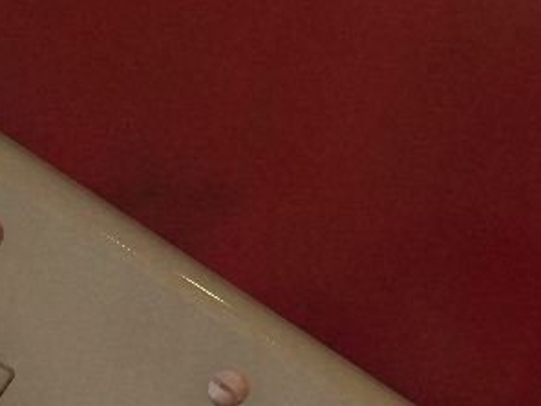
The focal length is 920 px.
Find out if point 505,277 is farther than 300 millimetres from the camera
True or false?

false

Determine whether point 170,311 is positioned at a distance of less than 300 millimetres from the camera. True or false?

true

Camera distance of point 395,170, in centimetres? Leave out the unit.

15.9

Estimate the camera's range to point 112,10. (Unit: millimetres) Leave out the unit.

140

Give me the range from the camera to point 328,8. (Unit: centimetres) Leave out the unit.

15.0

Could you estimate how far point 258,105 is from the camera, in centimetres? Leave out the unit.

14.9

